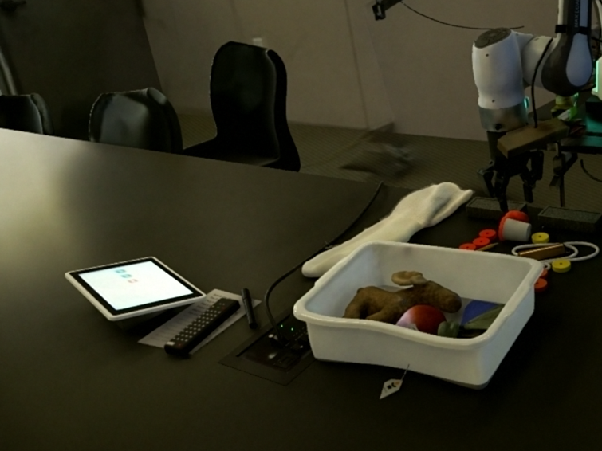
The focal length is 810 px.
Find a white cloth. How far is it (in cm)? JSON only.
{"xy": [426, 205], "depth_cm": 179.2}
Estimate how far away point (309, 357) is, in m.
1.37
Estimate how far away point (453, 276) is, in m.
1.45
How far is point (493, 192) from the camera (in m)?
1.56
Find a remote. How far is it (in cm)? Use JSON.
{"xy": [222, 307], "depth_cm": 153.5}
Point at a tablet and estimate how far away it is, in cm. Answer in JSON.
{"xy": [127, 298], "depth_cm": 152.7}
